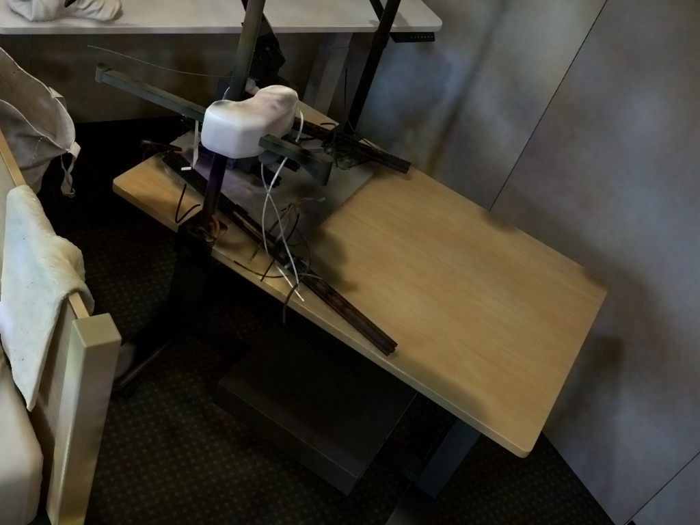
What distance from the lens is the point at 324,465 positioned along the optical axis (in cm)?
220.7

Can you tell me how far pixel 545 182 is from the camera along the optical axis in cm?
259.0

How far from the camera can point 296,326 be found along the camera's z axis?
2490 mm

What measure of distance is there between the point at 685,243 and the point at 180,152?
1351 mm

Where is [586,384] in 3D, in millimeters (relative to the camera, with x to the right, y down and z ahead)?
(740, 382, 2593)

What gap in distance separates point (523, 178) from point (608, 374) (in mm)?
665

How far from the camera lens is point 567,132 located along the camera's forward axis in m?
2.488

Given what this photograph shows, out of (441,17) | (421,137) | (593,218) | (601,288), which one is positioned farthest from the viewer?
(421,137)

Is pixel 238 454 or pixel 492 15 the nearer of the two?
pixel 238 454

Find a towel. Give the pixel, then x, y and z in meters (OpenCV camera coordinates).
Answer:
[35, 277], at (-0.515, 0.024, 1.357)

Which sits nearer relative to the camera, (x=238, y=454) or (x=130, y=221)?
(x=238, y=454)

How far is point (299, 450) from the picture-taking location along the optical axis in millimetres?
2224

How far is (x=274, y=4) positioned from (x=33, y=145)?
0.841 m

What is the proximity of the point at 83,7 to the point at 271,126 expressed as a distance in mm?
677

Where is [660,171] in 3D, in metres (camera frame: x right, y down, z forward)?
(0.846, -0.249, 2.254)

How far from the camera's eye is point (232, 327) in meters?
2.692

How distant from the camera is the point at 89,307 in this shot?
135.3 centimetres

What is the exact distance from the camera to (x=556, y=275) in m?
2.132
